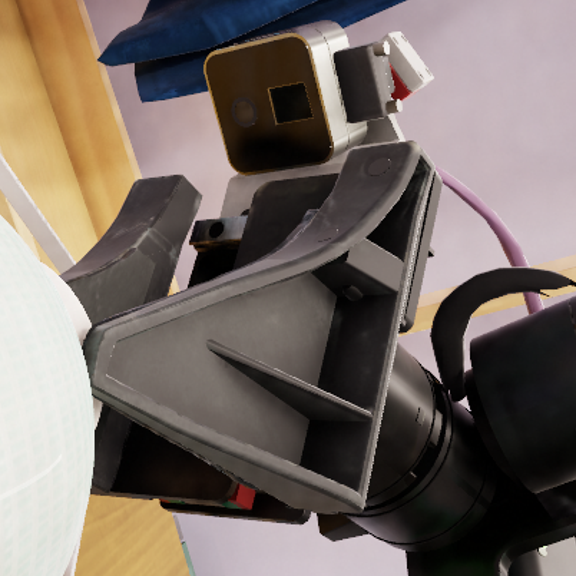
Point <360, 76> sits 0.33 m from the camera.
Point <533, 454> lies at roughly 0.33 m from the camera.
The z-distance from the camera to point <50, 99> is 0.83 m.
For point <89, 240> versus point <48, 241>, the deeper object is point <89, 240>.
In the real scene, point <240, 348> and point <533, 454> are separated by 0.13 m, point to point.
From the look of it, point <240, 348> is 0.24 m from the camera.
